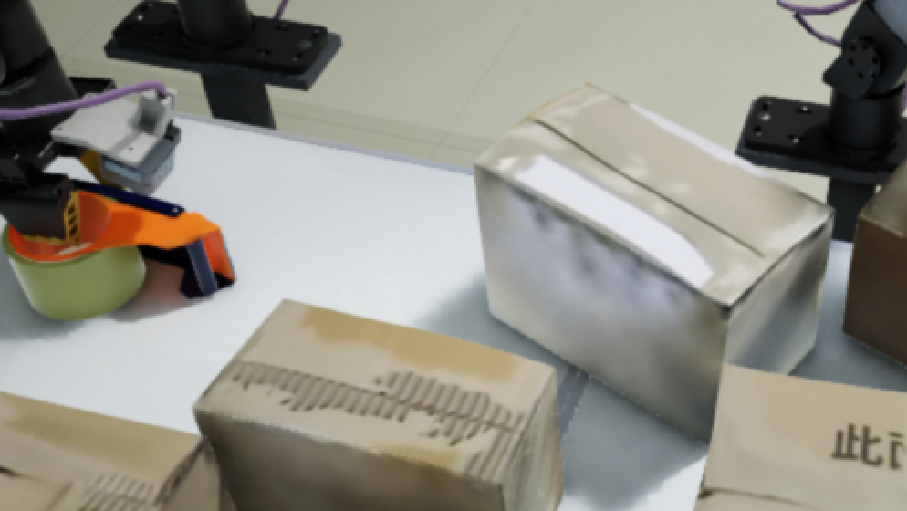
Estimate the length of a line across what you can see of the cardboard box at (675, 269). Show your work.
True size ≈ 27.5 cm
Endpoints: (483, 153), (808, 350)
Size in pixels = √((808 − 483)² + (350 − 153)²) = 380 px
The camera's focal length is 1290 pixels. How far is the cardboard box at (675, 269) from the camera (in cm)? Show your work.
Depth = focal length × true size / size in pixels = 1290 × 27.5 / 380 = 93.4 cm
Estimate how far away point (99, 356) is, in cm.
97.7
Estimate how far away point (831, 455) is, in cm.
71.3
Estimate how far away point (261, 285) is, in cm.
103.0
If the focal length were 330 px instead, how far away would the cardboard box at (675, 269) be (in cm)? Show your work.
Depth = focal length × true size / size in pixels = 330 × 27.5 / 380 = 23.9 cm
